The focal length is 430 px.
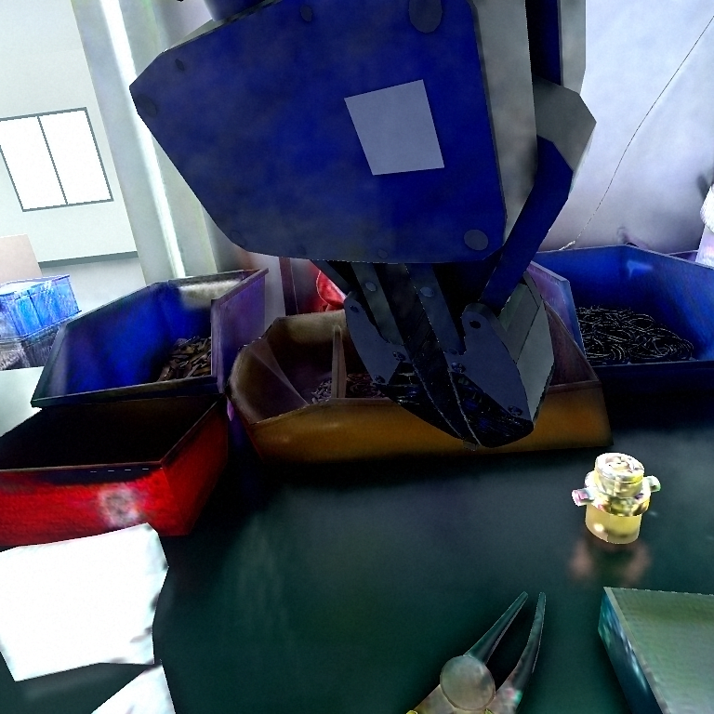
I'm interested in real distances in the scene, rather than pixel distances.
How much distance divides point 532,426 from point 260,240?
0.105 metres

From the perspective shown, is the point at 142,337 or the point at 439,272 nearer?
the point at 439,272

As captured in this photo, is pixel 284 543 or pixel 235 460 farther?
pixel 235 460

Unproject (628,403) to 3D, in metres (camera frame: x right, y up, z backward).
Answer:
(0.200, -0.034, -0.319)

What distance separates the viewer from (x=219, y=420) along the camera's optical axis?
0.927 feet

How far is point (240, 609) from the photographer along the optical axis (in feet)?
0.633

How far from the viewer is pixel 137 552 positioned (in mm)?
219

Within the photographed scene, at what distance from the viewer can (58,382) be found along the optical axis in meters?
0.310

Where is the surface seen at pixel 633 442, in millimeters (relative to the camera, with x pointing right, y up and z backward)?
(175, -55, -274)

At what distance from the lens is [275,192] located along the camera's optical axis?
0.310 ft

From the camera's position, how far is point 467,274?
117 millimetres

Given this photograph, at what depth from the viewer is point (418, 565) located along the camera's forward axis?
0.204m

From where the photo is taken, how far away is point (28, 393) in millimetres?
473

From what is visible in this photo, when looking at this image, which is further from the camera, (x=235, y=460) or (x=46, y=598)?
(x=235, y=460)

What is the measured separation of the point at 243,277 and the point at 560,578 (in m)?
0.384

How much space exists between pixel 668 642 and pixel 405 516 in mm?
123

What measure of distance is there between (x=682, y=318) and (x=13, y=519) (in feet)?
1.637
